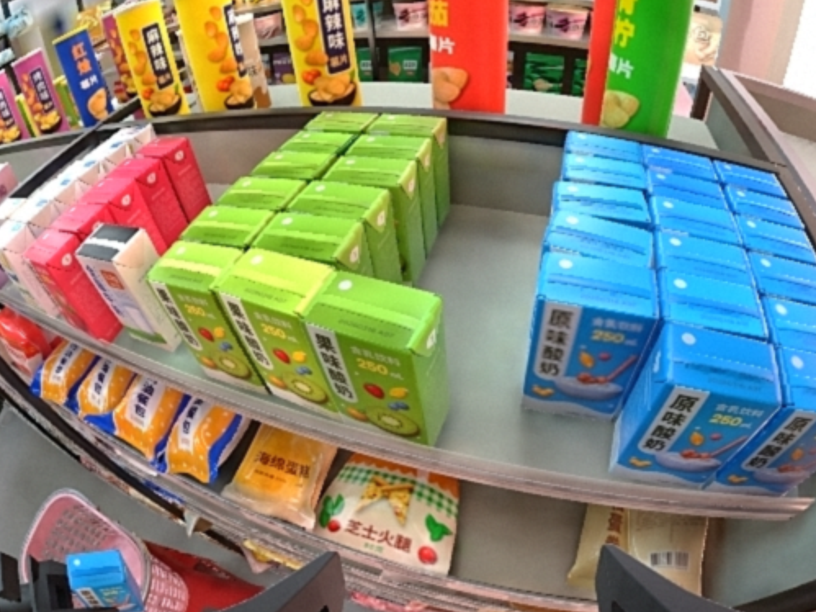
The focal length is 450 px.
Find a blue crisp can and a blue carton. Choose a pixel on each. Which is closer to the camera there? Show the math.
Blue crisp can: pixel (87, 66), depth ≈ 49.8 cm
Blue carton: pixel (578, 369), depth ≈ 25.4 cm
Compare the depths: 25.4 < 49.8
Answer: blue carton
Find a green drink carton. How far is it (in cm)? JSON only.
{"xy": [219, 344], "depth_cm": 26.5}
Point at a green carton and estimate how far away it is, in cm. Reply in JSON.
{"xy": [363, 360], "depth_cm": 21.5}
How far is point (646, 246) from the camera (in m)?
0.253
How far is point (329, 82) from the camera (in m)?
0.430
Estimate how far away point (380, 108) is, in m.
0.415
